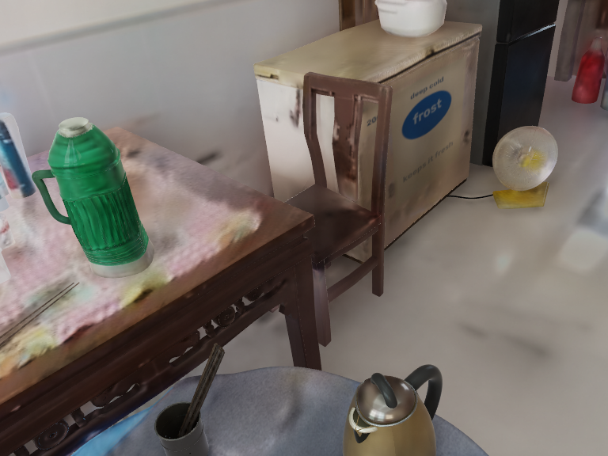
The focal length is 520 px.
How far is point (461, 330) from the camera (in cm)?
204.1
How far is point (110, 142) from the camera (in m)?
1.031
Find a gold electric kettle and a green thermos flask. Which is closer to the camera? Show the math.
Gold electric kettle: pixel (374, 431), depth: about 80.4 cm
Green thermos flask: pixel (81, 172), depth: about 99.2 cm
Compare the depths: 80.4 < 99.2
Closer: gold electric kettle
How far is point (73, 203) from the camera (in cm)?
103.1
